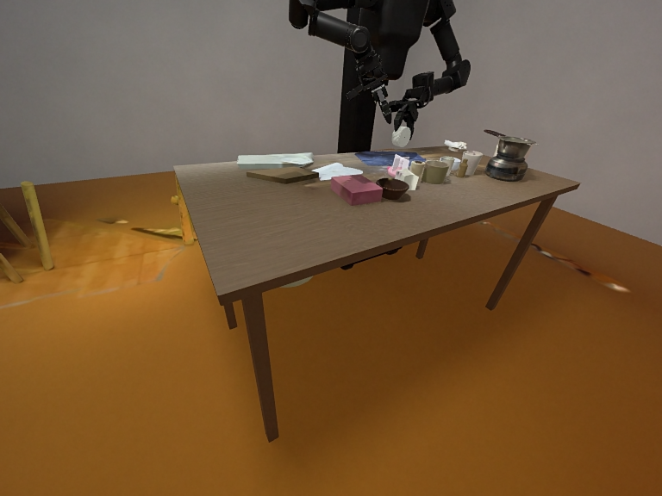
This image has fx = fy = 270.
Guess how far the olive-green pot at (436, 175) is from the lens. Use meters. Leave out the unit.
1.049
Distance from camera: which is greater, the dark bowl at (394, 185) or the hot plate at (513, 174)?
hot plate
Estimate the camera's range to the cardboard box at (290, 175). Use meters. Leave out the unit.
1.006
